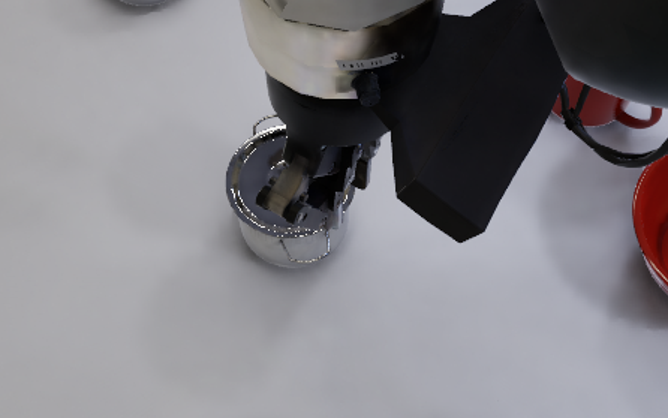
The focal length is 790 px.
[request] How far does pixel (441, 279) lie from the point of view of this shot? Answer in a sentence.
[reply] In this image, the depth of pixel (441, 279) is roughly 25.0 inches.
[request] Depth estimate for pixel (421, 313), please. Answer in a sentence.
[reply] The distance from the camera to pixel (421, 313) comes out to 24.5 inches.
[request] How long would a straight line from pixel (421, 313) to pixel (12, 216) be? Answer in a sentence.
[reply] The vector from pixel (421, 313) to pixel (12, 216) has a length of 13.8 inches.
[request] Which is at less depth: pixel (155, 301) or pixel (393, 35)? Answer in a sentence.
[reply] Weighing pixel (155, 301) against pixel (393, 35) for camera distance, the nearer is pixel (393, 35).
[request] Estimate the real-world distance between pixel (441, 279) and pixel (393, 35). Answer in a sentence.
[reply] The distance from pixel (441, 279) to pixel (393, 35) is 14.1 inches.
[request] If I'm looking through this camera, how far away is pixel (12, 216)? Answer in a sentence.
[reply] From the viewpoint of this photo, pixel (12, 216) is 26.1 inches away.
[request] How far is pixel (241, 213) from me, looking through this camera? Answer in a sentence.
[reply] The distance from the camera to pixel (241, 213) comes out to 23.0 inches.
